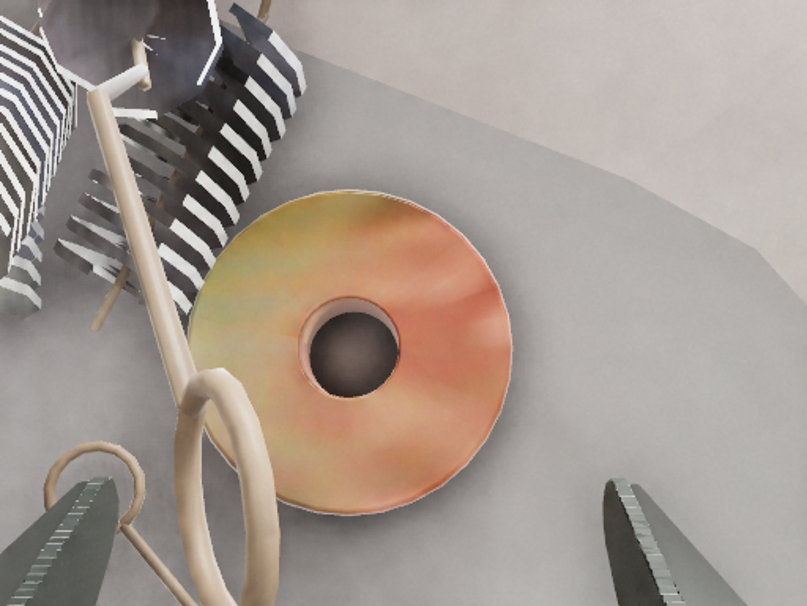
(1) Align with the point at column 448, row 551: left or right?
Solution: right
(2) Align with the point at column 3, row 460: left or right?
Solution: left
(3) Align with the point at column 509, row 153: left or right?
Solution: right
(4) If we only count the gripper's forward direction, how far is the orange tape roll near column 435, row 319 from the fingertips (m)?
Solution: 0.026 m
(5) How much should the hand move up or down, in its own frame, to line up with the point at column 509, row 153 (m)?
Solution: up: 0.020 m
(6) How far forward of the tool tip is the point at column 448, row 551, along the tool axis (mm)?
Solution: 18 mm
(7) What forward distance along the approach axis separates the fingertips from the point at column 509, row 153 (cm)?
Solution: 5.5 cm
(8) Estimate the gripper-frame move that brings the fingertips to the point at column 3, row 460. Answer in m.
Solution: left: 0.055 m, down: 0.018 m, forward: 0.026 m
